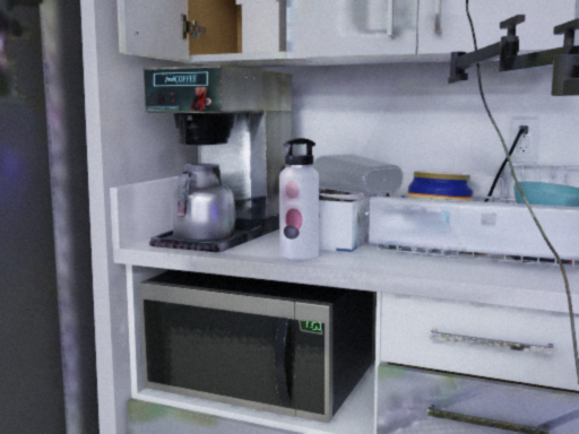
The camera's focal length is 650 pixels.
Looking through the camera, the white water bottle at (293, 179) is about one hundred forty-five centimetres away.
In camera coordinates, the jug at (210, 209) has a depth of one hundred sixty-two centimetres.
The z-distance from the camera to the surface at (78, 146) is one hundred seventy-two centimetres.
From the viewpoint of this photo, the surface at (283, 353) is one hundred fifty-one centimetres away.
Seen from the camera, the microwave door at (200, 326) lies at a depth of one hundred sixty-two centimetres.
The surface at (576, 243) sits one hundred thirty-seven centimetres from the camera.
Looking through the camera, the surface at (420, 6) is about one hundred fifty-four centimetres away.
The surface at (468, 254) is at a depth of one hundred fifty-four centimetres.
